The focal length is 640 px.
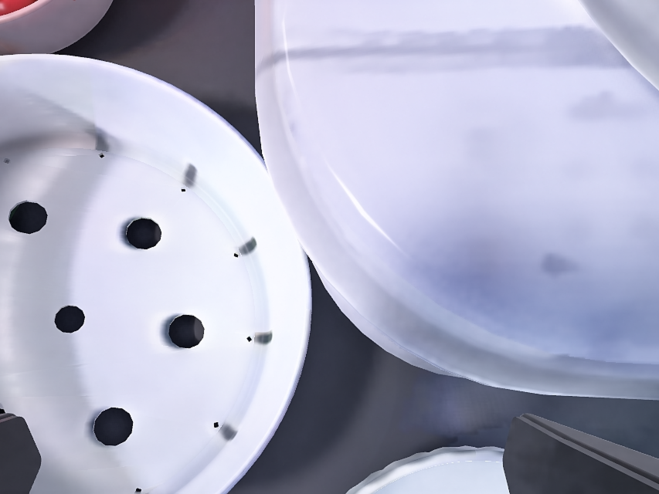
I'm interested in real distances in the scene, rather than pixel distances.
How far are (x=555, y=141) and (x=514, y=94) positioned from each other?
12 mm

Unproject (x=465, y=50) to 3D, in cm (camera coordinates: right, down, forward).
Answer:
(2.8, -4.0, 12.9)

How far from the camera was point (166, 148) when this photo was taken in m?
0.31

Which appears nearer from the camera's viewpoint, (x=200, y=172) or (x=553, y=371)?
(x=553, y=371)

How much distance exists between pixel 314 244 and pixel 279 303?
15.0 cm

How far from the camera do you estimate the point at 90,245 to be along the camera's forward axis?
0.30m

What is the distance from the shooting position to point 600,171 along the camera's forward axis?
0.404 ft

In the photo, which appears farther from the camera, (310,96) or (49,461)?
(49,461)

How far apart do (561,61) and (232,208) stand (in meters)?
0.21

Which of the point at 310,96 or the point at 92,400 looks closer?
the point at 310,96

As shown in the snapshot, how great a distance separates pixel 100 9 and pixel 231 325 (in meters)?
0.17

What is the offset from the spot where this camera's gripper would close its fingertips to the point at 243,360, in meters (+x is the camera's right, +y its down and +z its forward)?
(-0.031, 0.024, 0.201)

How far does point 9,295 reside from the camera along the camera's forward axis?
28.1 centimetres

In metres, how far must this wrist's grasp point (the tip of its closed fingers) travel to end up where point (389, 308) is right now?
0.04

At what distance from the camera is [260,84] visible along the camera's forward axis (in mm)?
145

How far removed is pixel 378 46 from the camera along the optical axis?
0.13 m

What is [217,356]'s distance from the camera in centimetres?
29.7

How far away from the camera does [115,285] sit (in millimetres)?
294

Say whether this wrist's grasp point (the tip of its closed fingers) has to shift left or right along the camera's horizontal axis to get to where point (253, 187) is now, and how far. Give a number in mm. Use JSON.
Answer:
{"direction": "left", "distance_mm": 24}

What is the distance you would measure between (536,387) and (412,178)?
54 mm

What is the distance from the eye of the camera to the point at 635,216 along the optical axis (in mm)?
121

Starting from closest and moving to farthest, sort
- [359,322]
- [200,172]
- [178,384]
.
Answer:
[359,322] < [178,384] < [200,172]

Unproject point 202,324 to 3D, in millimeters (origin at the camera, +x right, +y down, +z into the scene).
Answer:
(-60, 37, 301)

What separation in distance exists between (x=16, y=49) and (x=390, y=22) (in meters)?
0.25

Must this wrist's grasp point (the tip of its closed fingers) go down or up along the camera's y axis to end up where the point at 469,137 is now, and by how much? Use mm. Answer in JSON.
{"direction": "up", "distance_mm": 51}

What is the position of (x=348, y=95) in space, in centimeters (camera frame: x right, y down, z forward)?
(0.4, -3.1, 12.9)

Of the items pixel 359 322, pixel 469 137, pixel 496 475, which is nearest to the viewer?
pixel 469 137
